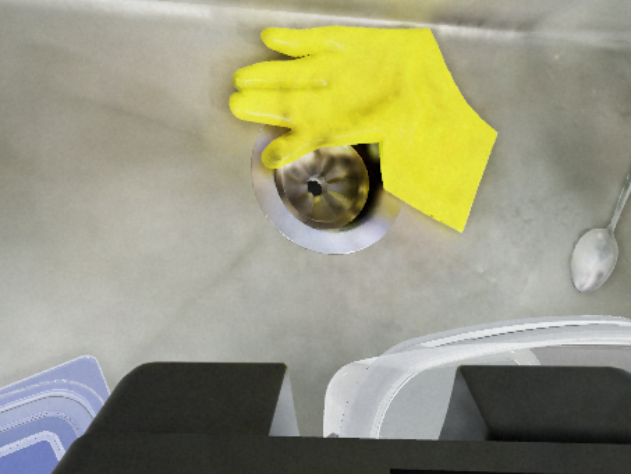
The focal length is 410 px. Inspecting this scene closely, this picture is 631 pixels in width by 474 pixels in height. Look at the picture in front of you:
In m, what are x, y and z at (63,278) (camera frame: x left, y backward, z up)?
(0.150, -0.244, -0.025)

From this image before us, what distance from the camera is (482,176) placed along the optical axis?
1.138 ft

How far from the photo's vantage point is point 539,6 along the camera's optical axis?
1.109ft

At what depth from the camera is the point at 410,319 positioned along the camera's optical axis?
31.0 centimetres

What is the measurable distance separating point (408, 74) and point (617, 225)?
23.8 centimetres

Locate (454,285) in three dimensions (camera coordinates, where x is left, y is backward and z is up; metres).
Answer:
(-0.109, -0.326, -0.038)

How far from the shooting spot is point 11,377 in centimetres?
22.9

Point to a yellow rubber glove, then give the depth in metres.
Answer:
[432,140], 0.329 metres

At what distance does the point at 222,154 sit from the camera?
0.29 m

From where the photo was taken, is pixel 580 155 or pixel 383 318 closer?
pixel 383 318

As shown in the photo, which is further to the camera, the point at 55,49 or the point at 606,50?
the point at 606,50

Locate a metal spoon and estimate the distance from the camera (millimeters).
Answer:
[594, 246], 356 millimeters

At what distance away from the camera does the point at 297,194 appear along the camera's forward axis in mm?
336

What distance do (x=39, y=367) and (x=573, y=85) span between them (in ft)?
1.55

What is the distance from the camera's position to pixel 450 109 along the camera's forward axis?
1.097ft

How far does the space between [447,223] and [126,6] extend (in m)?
0.27

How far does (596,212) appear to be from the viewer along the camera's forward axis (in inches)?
14.70

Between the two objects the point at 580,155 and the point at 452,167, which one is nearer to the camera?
the point at 452,167

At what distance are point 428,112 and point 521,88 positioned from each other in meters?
0.10
